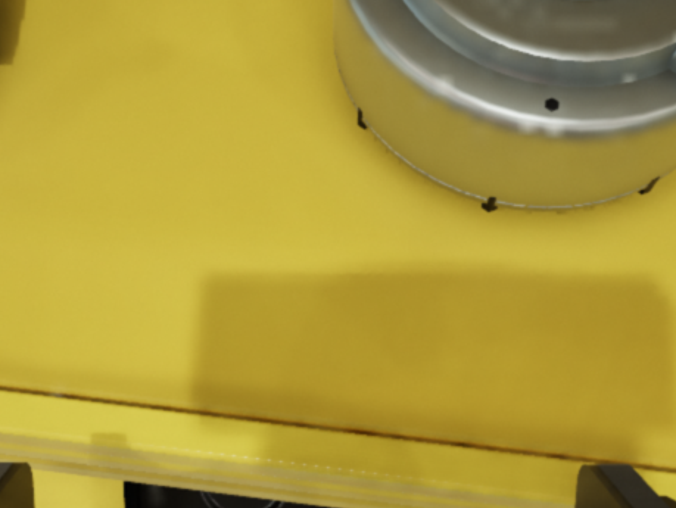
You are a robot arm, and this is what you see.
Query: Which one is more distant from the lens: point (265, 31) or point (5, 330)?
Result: Point (265, 31)
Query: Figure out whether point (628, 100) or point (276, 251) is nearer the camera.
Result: Point (628, 100)
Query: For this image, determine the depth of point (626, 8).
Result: 18.0 cm
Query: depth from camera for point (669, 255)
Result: 20.8 cm
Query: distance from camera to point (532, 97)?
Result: 18.0 cm
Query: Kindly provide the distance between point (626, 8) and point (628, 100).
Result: 1.7 cm
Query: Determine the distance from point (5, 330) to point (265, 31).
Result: 9.5 cm
